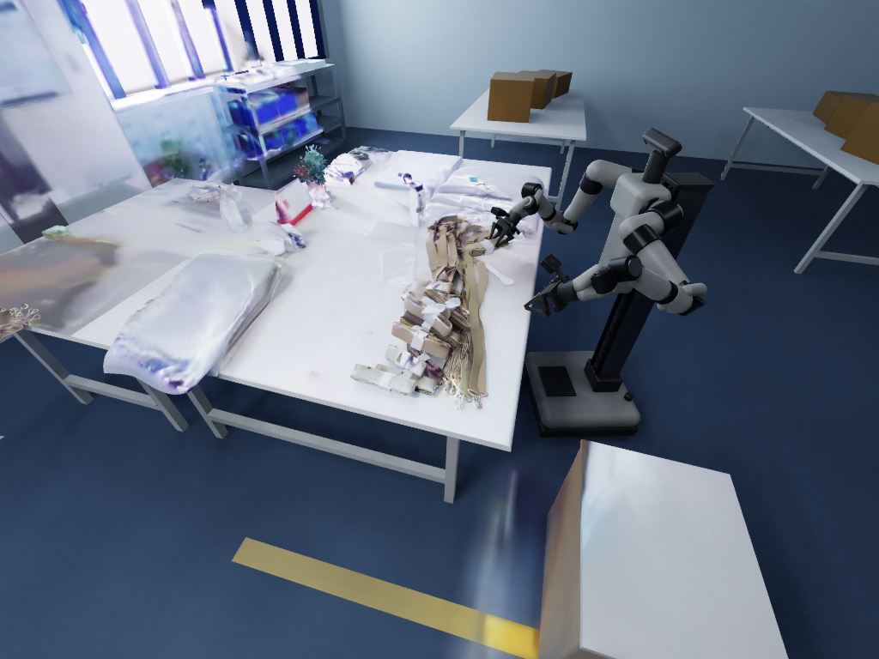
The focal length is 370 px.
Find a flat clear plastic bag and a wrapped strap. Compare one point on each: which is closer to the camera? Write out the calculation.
Flat clear plastic bag: at (397, 268), depth ~ 161.8 cm
Wrapped strap: at (427, 311), depth ~ 114.4 cm
Comparison: 114.4 < 161.8
Answer: wrapped strap
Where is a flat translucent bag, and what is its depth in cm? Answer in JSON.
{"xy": [407, 235], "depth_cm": 184.5}
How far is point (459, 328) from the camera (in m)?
1.27
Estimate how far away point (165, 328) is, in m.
1.16
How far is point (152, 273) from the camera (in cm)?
157.2
